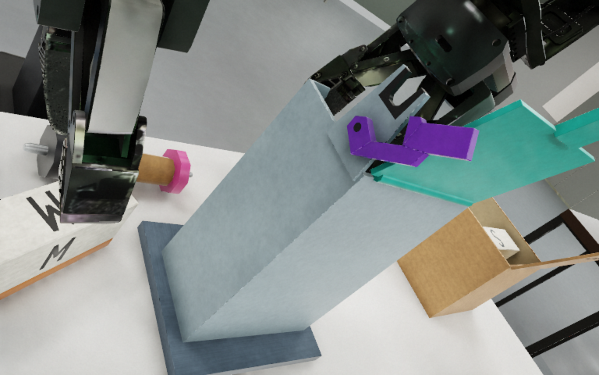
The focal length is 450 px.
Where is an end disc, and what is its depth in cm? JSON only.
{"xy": [181, 168], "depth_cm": 49.0}
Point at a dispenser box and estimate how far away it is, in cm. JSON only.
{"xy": [221, 320], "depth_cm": 38.4}
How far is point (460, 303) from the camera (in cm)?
72.0
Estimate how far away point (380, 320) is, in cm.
62.6
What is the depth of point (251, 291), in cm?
35.9
